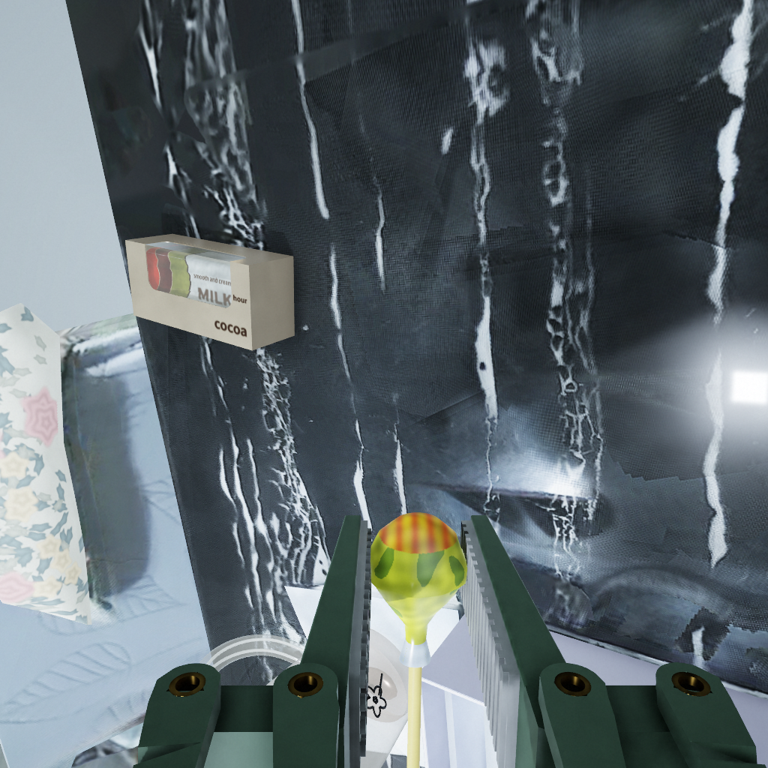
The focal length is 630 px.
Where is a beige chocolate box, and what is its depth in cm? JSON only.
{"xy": [164, 265], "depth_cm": 35.5}
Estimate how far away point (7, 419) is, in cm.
48.9
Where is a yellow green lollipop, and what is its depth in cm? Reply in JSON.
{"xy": [418, 589], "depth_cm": 16.1}
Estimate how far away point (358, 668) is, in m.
0.118
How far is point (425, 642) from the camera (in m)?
0.179
